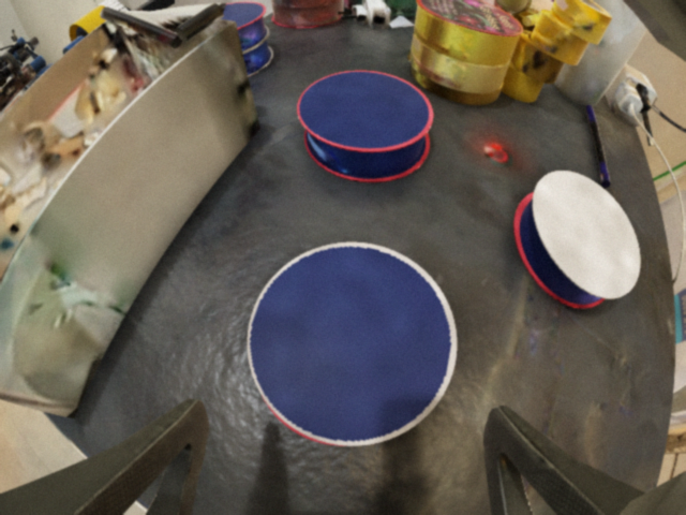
sideways and vertical correction to aim the gripper at the yellow spool seen at <459, 39> in mm? Number only. Count right and down as positive.
Answer: [86, -161]
Horizontal and vertical move so the jaws point at the yellow roll seen at <557, 39> in mm? Number only. Count right and down as positive.
Answer: [181, -181]
What's the left-right separation from the fingertips to the blue spool seen at <329, 310> in mm? Number only. Positive means right.
Answer: -9
how far is pixel <163, 221> away from the gripper tips
(Unit: mm) Number only.
Answer: 162
In gripper-forward terms, how far away is the blue spool seen at <329, 310> from the tips in mm? Number only.
Answer: 62
If the hand keeps moving straight where it points, how far until the fingertips are level with the yellow spool seen at <459, 39> in mm? Number only.
Answer: 193
